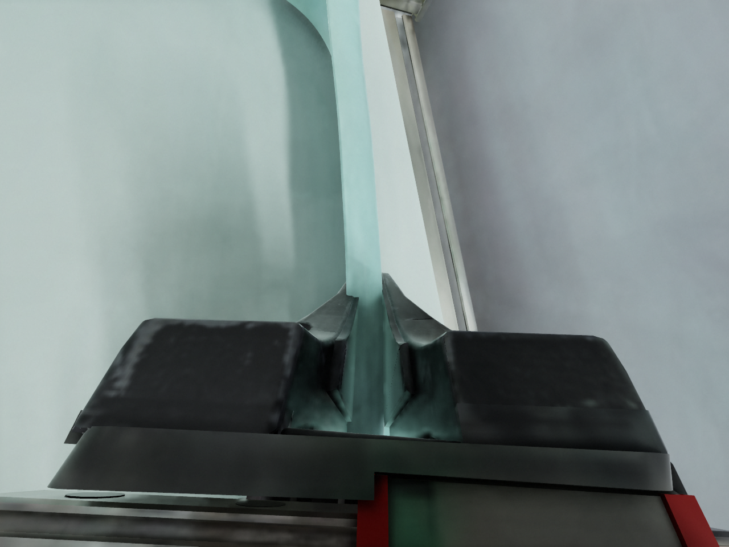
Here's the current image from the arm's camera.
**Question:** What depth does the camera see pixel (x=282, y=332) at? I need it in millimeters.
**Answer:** 34 mm

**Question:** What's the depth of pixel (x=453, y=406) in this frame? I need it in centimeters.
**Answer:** 3.1 cm

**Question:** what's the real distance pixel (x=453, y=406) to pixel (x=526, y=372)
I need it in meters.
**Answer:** 0.009 m

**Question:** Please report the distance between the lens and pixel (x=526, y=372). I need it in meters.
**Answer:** 0.032 m

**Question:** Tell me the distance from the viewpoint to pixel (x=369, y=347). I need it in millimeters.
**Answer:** 110 mm

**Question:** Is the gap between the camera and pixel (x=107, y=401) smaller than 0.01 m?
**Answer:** No

